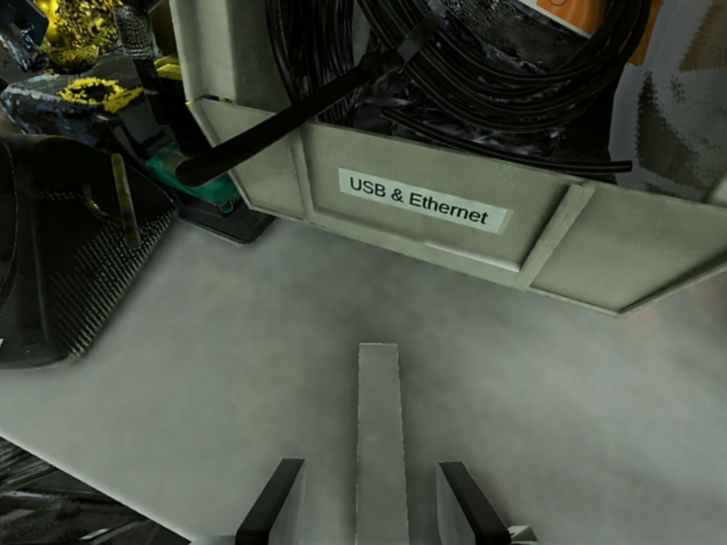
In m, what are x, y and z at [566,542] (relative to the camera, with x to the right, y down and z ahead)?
(0.072, 0.096, 0.110)

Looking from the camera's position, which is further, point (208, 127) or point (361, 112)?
point (361, 112)

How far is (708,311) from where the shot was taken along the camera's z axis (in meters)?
0.17

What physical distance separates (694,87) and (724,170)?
0.06 metres

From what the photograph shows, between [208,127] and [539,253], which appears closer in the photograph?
[539,253]

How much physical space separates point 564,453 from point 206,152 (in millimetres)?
171

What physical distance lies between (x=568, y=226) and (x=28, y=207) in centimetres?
21.6

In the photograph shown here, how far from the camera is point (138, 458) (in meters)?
0.13

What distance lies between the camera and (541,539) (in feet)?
0.36

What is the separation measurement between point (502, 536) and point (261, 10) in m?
0.19

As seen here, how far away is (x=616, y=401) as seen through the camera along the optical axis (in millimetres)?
140

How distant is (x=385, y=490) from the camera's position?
100mm

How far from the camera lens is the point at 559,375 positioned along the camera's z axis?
148 mm

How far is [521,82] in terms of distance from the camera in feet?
0.47

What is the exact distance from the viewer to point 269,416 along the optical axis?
0.14 meters

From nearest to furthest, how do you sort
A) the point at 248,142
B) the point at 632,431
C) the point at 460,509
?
the point at 460,509 < the point at 248,142 < the point at 632,431

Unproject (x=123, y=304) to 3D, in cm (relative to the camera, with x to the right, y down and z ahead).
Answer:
(-13.4, 1.8, 17.8)

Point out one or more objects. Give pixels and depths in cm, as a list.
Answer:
- coiled black cable (413, 43): 13.5 cm
